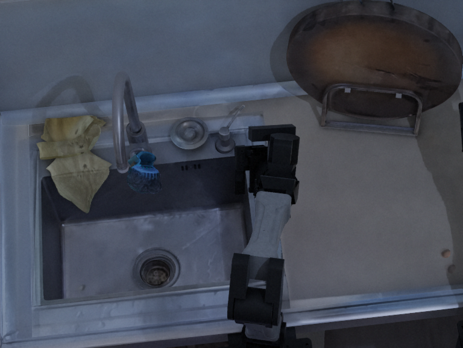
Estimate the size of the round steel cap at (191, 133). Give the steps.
Physical size ≈ 8.5 cm
Opposite edges: (170, 133), (208, 133)
Apparent size = 208 - 170 = 38 px
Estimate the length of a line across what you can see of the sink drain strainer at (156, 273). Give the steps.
Physical size ≈ 6.3 cm
Opposite edges: (143, 273), (169, 273)
Apparent size = 169 - 143 = 26 px
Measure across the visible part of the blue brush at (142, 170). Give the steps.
Physical size ≈ 9.2 cm
Opposite edges: (142, 151), (144, 193)
Apparent size = sqrt((144 - 142)^2 + (193 - 151)^2) = 42 px
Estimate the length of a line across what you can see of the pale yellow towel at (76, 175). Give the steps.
Physical size ≈ 22.4 cm
Opposite edges: (68, 117), (82, 210)
Apparent size = sqrt((82 - 68)^2 + (210 - 117)^2) = 94 px
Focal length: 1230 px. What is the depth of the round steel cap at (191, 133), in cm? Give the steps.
Distance = focal length * physical size / apparent size = 1230 * 8.5 / 38 = 275.1 cm
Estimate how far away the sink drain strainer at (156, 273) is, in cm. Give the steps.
Distance = focal length * physical size / apparent size = 1230 * 6.3 / 26 = 298.0 cm
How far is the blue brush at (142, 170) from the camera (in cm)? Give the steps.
Distance = focal length * physical size / apparent size = 1230 * 9.2 / 42 = 269.4 cm
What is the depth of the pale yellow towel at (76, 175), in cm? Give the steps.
Distance = focal length * physical size / apparent size = 1230 * 22.4 / 94 = 293.1 cm
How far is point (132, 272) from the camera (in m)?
2.869
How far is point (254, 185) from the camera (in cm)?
233.8
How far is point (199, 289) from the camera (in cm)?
259.3
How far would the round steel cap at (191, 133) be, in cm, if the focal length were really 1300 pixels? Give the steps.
Distance = focal length * physical size / apparent size = 1300 * 8.5 / 38 = 290.8 cm
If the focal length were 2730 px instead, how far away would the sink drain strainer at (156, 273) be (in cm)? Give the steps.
Distance = focal length * physical size / apparent size = 2730 * 6.3 / 26 = 661.5 cm
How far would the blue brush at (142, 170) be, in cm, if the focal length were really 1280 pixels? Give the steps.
Distance = focal length * physical size / apparent size = 1280 * 9.2 / 42 = 280.4 cm
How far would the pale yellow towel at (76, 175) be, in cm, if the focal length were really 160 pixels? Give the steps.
Distance = focal length * physical size / apparent size = 160 * 22.4 / 94 = 38.1 cm
